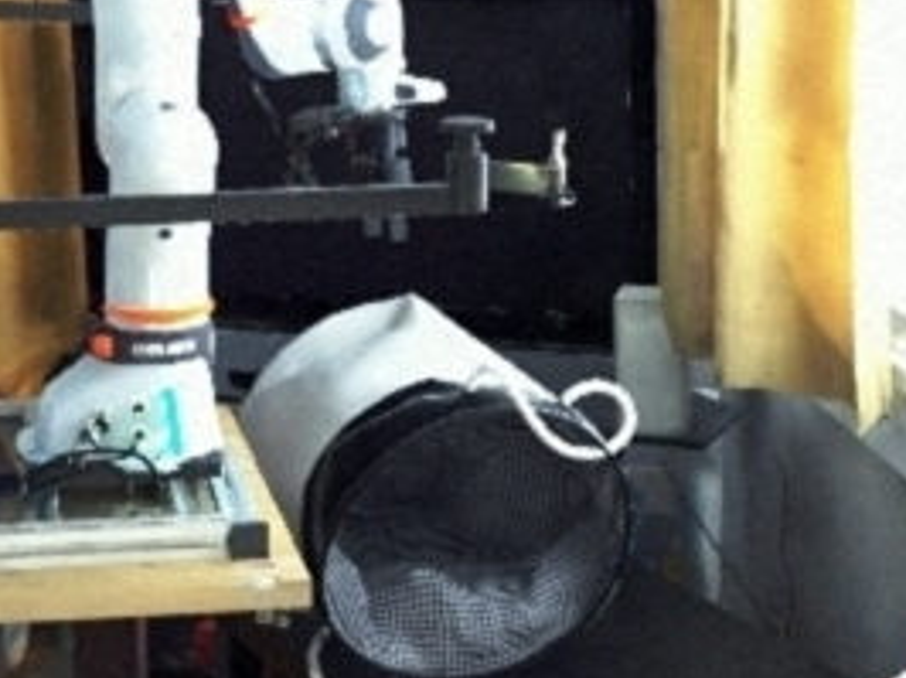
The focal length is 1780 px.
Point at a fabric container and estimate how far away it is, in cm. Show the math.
Location: (413, 485)
Endpoints: (400, 296), (510, 674)
Span in the image = sqrt((510 - 400)^2 + (674 - 296)^2) = 394 px
Actual span: about 51.8 cm
Distance = focal length * actual span / span in the image = 1780 * 51.8 / 394 = 234.0 cm
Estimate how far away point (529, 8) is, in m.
2.82
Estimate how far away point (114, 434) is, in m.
1.88
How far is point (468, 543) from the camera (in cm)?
229.4
